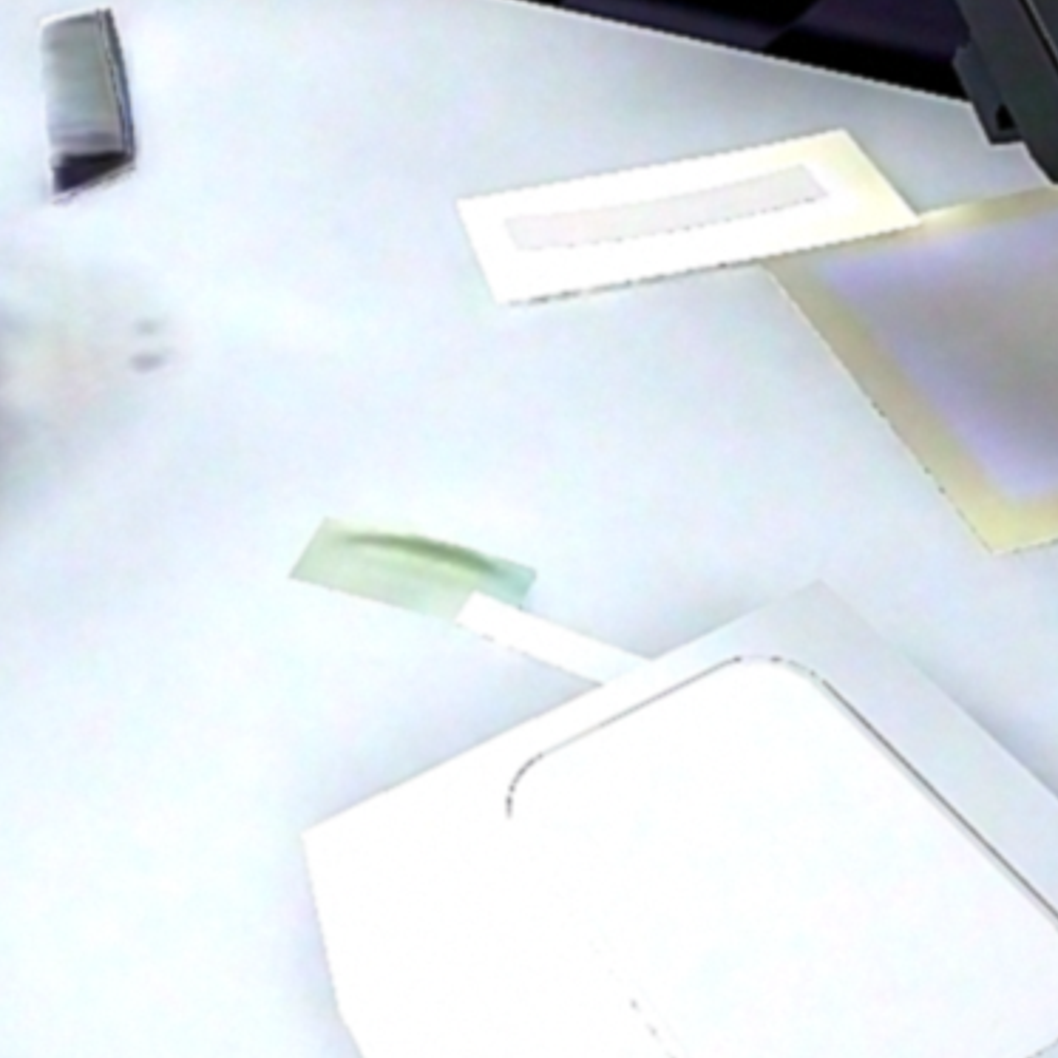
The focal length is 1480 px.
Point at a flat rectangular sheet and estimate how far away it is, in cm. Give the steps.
Pixel: (520, 270)
Opposite edges: (477, 253), (884, 177)
Span in the image = sqrt((884 - 477)^2 + (253 - 177)^2) = 414 px
True span ≈ 9.6 cm
Depth = focal length * true span / span in the image = 1480 * 9.6 / 414 = 34.3 cm
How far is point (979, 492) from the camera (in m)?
0.27
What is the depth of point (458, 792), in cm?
18.0
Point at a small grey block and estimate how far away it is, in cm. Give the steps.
Pixel: (89, 160)
Opposite edges: (43, 109), (129, 100)
Span in the image = sqrt((129 - 43)^2 + (109 - 100)^2) = 86 px
True span ≈ 2.4 cm
Depth = focal length * true span / span in the image = 1480 * 2.4 / 86 = 41.3 cm
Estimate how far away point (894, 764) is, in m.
0.18
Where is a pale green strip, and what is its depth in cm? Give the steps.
Pixel: (409, 563)
Opposite edges: (309, 544), (521, 601)
Span in the image = sqrt((521 - 309)^2 + (601 - 544)^2) = 220 px
True span ≈ 4.1 cm
Depth = focal length * true span / span in the image = 1480 * 4.1 / 220 = 27.6 cm
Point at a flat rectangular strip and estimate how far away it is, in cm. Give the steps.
Pixel: (656, 219)
Opposite edges: (511, 238), (816, 184)
Span in the image = sqrt((816 - 511)^2 + (238 - 184)^2) = 310 px
True span ≈ 7.2 cm
Depth = focal length * true span / span in the image = 1480 * 7.2 / 310 = 34.4 cm
